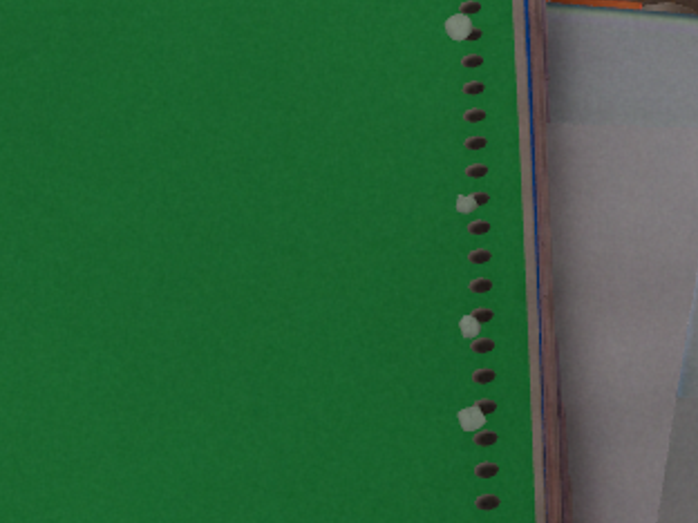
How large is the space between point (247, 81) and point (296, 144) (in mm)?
16

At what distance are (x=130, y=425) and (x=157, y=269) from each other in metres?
0.031

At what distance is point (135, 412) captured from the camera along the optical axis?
2.145 ft

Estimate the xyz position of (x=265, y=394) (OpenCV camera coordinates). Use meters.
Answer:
(-0.011, 0.017, 0.654)

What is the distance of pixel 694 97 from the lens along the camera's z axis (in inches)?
27.67

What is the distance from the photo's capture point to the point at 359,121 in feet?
2.278

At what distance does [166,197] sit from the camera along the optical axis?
27.01 inches

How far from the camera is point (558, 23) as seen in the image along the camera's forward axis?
2.356 ft

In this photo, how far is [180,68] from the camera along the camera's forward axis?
707 millimetres

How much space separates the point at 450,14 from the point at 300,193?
0.042 meters

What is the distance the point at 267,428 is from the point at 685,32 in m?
0.103

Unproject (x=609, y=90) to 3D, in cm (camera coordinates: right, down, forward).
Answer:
(3.7, -2.4, 70.5)

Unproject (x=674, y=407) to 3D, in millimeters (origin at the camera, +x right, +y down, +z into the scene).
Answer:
(42, 19, 655)

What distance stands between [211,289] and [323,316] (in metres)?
0.017

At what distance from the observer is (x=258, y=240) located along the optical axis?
0.677m

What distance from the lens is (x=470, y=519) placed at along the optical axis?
2.075 feet

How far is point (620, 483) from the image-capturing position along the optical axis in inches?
25.48
